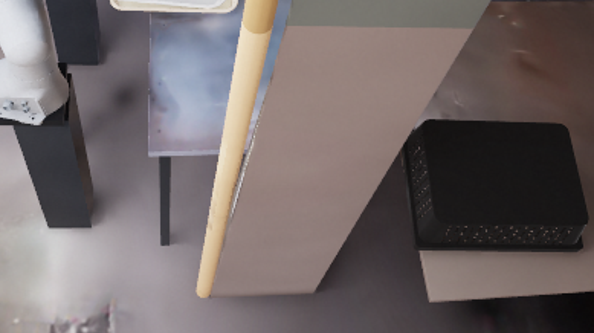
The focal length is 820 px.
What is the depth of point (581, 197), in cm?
180.3
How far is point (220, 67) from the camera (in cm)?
214.9
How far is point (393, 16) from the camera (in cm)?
126.9
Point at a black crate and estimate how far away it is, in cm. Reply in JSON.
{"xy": [483, 168], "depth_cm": 180.9}
